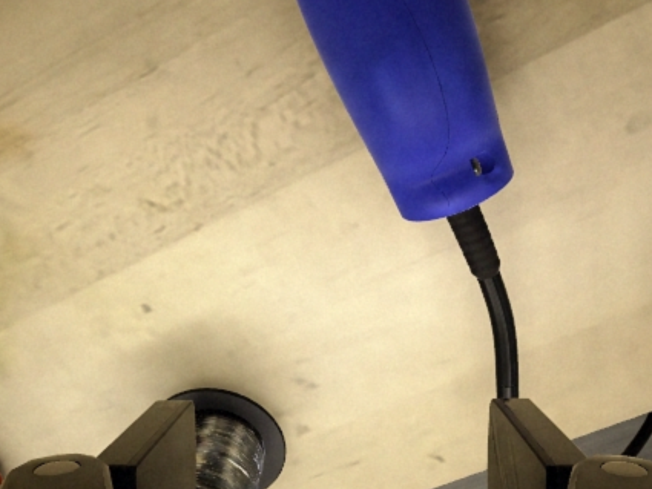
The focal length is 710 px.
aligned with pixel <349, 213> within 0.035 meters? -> nope
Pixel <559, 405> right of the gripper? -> yep
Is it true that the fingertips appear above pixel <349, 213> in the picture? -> nope
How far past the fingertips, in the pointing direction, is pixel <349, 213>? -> 10 centimeters
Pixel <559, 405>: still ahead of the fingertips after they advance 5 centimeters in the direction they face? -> yep
